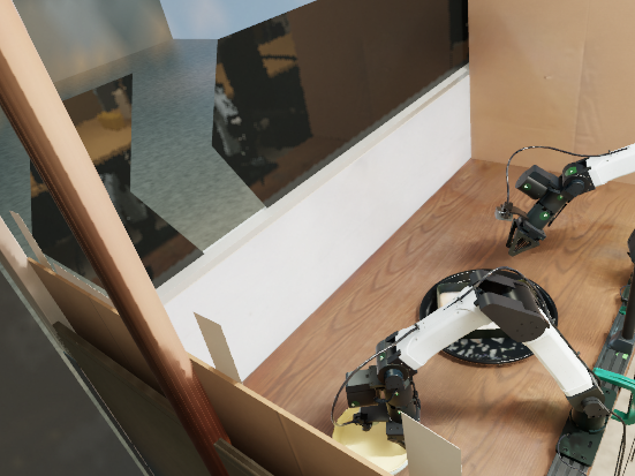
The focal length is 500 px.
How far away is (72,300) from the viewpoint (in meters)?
0.820

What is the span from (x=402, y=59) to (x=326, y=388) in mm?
1054

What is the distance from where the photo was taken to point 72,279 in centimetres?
77.0

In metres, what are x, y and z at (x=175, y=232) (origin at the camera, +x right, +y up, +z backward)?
(-0.309, 0.013, -1.117)

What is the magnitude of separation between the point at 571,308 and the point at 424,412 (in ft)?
1.672

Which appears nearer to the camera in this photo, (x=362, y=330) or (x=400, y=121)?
(x=362, y=330)

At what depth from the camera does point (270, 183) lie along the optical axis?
1300 millimetres

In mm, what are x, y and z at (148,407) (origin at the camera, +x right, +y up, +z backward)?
(-257, -257, -779)

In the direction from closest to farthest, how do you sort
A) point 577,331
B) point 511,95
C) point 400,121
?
point 577,331 → point 400,121 → point 511,95

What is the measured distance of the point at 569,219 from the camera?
1.632m

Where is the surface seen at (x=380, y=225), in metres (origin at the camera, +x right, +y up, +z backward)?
(0.215, 0.043, -1.691)

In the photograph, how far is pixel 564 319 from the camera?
1290 millimetres

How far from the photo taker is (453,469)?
354 millimetres

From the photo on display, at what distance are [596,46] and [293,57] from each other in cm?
102.6

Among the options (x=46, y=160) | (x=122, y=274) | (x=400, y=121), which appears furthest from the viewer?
(x=400, y=121)

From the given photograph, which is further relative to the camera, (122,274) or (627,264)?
(627,264)

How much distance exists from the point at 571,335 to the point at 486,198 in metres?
0.708

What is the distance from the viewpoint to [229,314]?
1.252 m

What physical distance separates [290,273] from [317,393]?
328mm

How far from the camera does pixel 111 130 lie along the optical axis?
95.6 cm

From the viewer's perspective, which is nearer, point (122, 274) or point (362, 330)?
point (122, 274)

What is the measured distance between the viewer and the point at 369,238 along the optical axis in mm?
1655

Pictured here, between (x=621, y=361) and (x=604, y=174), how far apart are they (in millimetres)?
438
